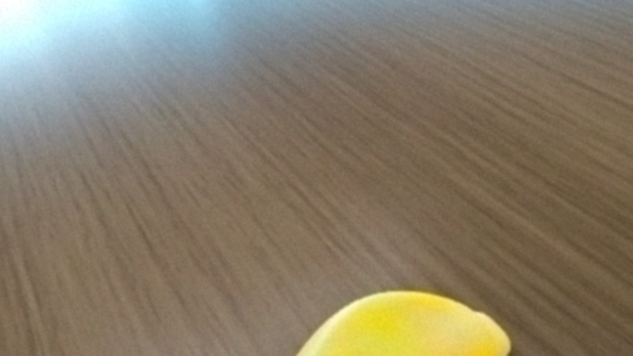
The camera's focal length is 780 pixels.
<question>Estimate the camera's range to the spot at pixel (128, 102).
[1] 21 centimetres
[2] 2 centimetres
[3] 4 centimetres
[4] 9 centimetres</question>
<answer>1</answer>
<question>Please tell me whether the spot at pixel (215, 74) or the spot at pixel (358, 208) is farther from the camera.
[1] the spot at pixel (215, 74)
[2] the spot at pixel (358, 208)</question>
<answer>1</answer>
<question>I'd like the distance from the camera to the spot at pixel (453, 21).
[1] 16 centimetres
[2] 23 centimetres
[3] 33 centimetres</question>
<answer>2</answer>
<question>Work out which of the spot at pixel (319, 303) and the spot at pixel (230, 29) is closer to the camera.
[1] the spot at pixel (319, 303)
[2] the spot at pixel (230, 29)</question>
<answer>1</answer>
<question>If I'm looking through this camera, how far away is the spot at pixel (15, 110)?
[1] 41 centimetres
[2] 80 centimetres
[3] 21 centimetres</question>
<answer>3</answer>
